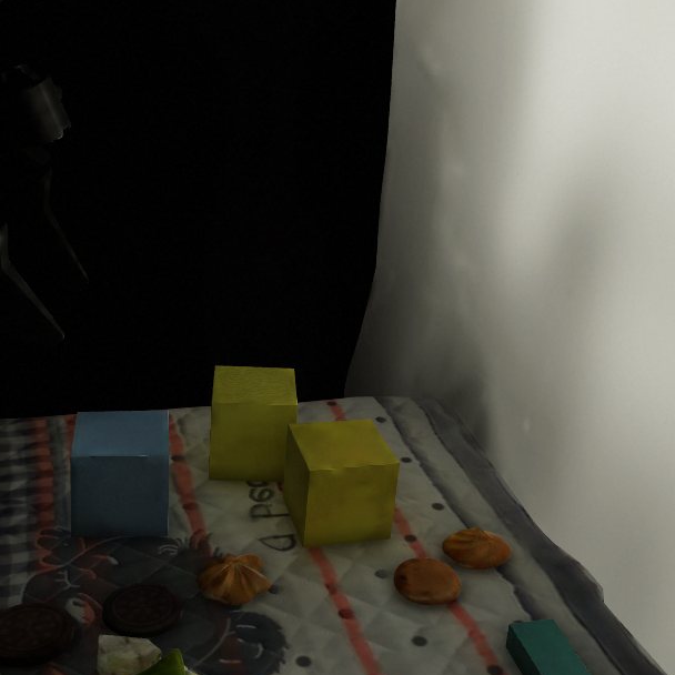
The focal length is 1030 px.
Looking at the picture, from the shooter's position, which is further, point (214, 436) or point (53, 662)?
point (214, 436)

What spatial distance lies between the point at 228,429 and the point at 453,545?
175 mm

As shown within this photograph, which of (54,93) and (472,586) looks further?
(472,586)

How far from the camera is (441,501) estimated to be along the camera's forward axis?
0.74 meters

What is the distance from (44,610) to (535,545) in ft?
1.04

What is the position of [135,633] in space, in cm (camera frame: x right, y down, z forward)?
(-11.2, 16.4, 58.7)

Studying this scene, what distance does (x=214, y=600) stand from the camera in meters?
0.62

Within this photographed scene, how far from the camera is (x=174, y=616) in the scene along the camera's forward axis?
0.60 metres

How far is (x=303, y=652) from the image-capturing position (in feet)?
1.94

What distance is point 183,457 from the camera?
2.525 feet

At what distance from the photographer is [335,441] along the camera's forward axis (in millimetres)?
691

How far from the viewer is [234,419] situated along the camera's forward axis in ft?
2.38

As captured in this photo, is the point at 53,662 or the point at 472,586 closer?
the point at 53,662

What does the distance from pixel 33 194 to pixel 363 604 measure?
0.33 metres

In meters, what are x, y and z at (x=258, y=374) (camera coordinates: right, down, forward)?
(-0.059, 0.027, 0.765)

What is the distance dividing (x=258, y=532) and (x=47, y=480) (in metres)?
0.15

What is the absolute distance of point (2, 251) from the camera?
0.55 m
